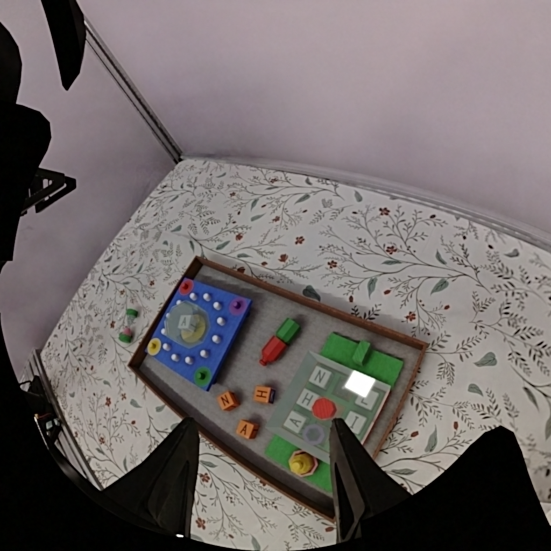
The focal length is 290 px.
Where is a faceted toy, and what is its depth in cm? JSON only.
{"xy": [288, 334], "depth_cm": 36.0}
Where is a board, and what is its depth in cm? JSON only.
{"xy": [198, 345], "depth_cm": 38.6}
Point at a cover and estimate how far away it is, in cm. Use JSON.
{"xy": [301, 424], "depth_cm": 26.2}
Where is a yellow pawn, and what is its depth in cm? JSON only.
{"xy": [303, 464], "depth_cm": 25.6}
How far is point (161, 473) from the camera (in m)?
0.063
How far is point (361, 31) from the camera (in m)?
0.250
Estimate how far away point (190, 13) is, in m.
0.321
